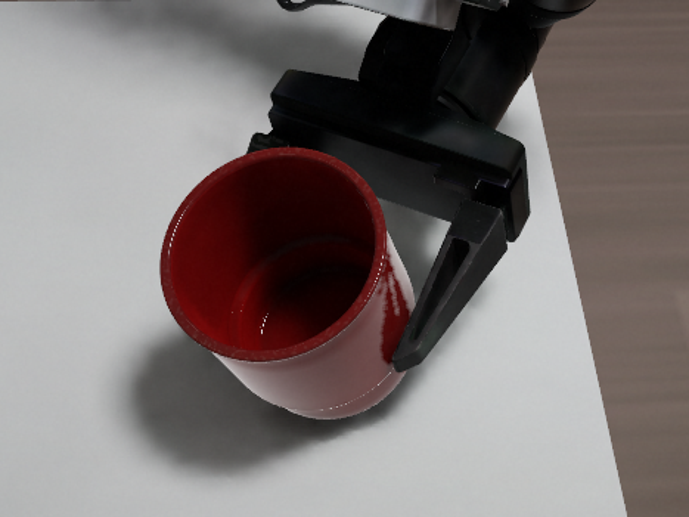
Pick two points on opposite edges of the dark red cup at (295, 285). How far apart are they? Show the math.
Real span ≈ 7.8 cm
Endpoints: (225, 365), (375, 195)
Span in the image = √((375 - 225)² + (365 - 195)²) = 227 px
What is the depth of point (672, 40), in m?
2.025
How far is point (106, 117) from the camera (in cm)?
64.1
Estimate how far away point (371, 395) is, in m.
0.498
